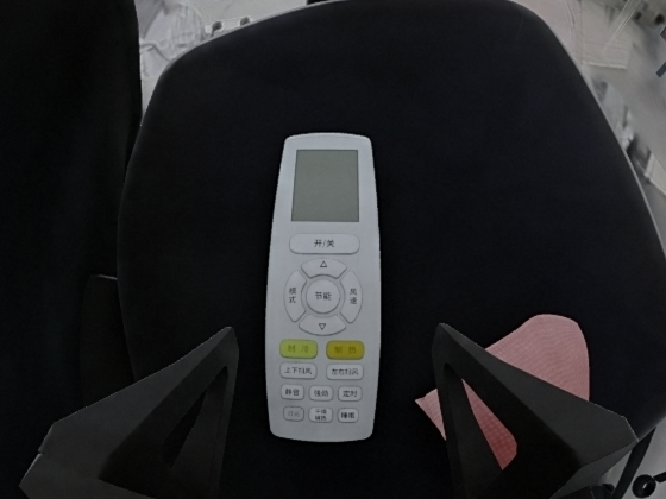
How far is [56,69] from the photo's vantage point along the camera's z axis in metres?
0.122

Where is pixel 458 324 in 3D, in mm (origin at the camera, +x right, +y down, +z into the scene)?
(68, 41, 163)

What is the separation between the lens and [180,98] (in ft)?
0.749

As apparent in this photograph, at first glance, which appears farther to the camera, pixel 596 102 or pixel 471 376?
pixel 596 102

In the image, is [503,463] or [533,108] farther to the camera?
[533,108]

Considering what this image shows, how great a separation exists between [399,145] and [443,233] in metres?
0.066

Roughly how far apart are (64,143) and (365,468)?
0.831 ft

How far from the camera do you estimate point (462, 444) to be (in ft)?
0.274

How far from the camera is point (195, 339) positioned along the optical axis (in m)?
0.159

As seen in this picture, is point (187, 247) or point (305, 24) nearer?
point (187, 247)

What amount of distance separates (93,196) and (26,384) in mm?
132

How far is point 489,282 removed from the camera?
17.1 cm

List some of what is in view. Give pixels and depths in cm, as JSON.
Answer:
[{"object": "white remote control", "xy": [339, 339], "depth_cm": 13.4}]

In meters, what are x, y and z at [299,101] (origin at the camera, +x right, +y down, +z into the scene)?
(-0.025, -0.108, 0.216)

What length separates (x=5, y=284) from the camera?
0.094m

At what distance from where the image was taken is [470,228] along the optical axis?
0.180 meters

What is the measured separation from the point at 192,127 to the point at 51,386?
190 millimetres

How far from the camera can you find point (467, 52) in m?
0.221
